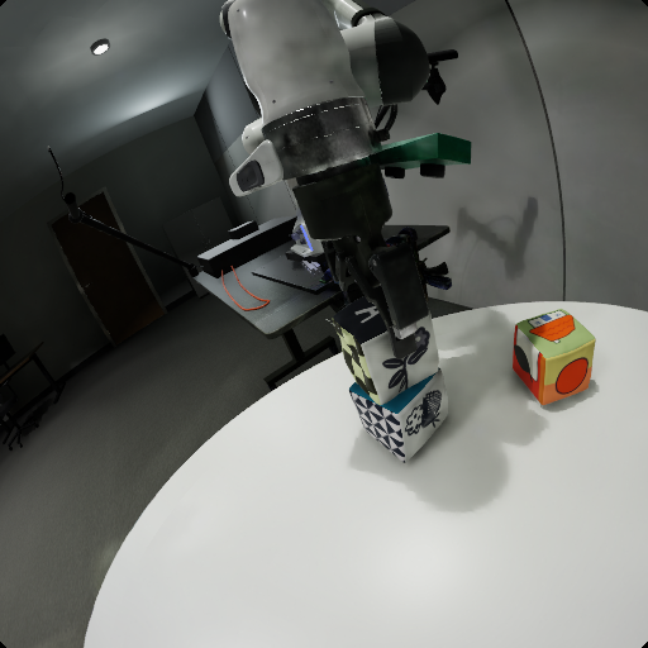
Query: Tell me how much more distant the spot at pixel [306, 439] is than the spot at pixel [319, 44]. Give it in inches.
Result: 9.7 inches
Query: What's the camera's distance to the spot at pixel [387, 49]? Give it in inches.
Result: 8.0 inches
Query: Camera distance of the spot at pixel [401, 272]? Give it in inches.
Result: 8.2 inches
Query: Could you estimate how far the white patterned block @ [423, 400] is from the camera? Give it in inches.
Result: 11.7 inches
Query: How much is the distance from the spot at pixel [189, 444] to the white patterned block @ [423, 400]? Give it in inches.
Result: 66.7 inches
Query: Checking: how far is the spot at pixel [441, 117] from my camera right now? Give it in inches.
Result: 47.8 inches
